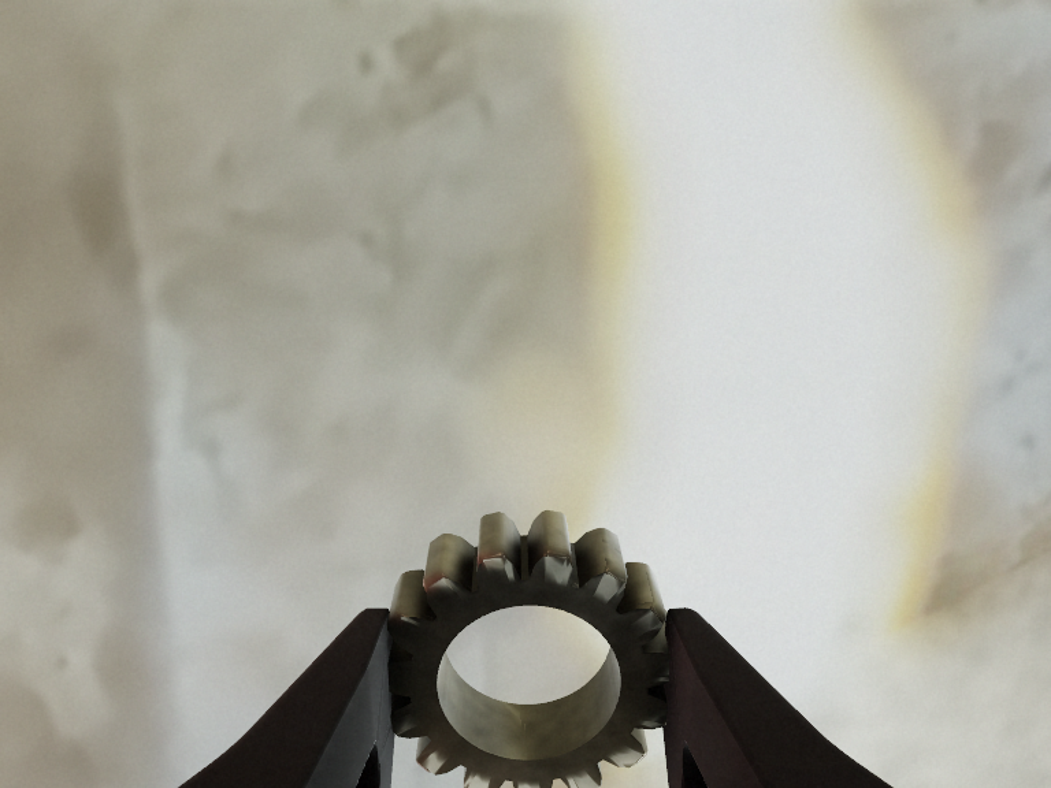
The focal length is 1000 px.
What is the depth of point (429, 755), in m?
0.113
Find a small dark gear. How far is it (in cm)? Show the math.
Pixel: (609, 720)
Edges: (391, 649), (669, 649)
Size in pixels = 669 - 391 = 278 px
Actual size ≈ 3.1 cm
Distance = focal length × actual size / size in pixels = 1000 × 3.1 / 278 = 11.2 cm
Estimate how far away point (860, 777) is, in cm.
7.3
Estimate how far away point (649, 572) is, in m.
0.113
